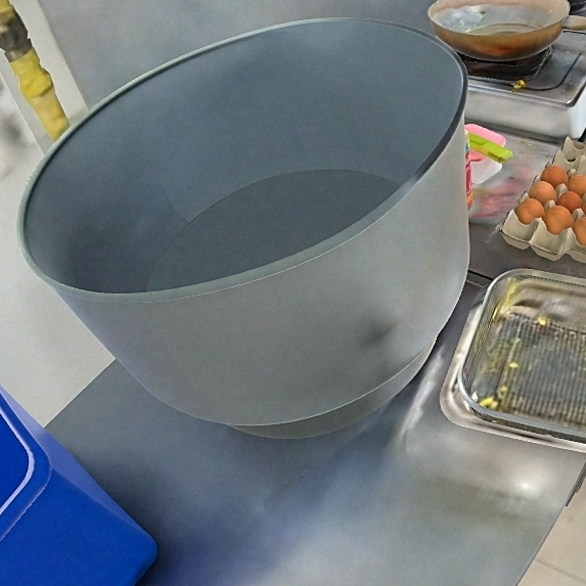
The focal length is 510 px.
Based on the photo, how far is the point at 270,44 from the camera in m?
0.66

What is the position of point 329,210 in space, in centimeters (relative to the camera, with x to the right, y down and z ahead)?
(5.9, -13.4, 81.9)

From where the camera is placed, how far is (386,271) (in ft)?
1.21

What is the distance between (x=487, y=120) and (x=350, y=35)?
46.9cm

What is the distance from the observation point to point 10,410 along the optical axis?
1.457 feet

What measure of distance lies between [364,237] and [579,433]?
1.087ft

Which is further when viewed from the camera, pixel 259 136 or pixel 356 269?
pixel 259 136

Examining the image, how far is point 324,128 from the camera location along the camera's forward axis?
2.442 ft

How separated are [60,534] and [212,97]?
1.957 feet

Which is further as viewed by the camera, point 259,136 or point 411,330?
point 259,136

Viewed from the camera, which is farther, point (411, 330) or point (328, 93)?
point (328, 93)

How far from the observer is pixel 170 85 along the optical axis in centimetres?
67.1

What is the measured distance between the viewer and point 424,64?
53.3 cm

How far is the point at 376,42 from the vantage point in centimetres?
58.2

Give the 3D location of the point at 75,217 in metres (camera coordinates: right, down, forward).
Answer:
(-0.274, -0.086, 0.600)

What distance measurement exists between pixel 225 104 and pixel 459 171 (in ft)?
1.40

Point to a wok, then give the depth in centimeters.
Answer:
(500,38), 79.0 centimeters

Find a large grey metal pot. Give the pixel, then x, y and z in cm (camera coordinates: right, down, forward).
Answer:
[188,226], at (-16.0, -9.8, 76.7)

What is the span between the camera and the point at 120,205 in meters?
0.69
